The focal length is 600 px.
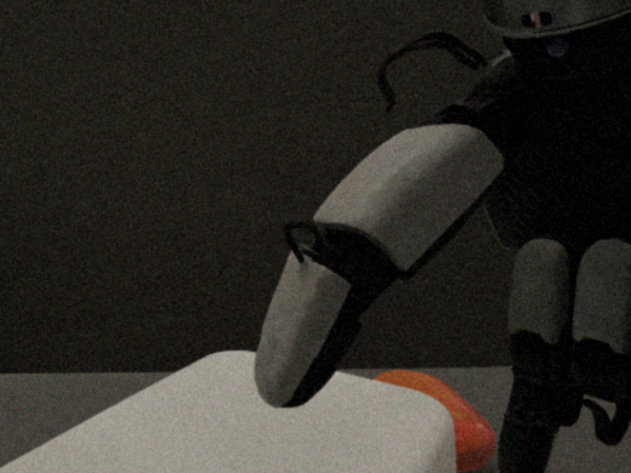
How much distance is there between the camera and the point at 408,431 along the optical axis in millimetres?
344

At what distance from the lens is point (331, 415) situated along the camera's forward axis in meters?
0.355

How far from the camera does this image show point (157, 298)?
80.6 cm

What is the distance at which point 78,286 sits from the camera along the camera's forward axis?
2.549 feet

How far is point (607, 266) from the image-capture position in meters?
0.190

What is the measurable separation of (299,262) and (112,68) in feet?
2.125

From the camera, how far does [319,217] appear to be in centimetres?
19.5

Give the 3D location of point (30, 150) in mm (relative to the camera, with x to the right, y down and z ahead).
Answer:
(-376, -111, 734)

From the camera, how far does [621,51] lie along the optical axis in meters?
0.182

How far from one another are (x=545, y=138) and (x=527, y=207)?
0.101 feet

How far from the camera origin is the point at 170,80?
763mm

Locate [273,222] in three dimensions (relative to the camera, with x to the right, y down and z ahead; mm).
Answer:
(-66, -17, 826)

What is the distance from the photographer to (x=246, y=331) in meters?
0.844

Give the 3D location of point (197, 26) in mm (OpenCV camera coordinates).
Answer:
(-158, -266, 760)

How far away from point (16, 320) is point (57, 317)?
0.057 metres
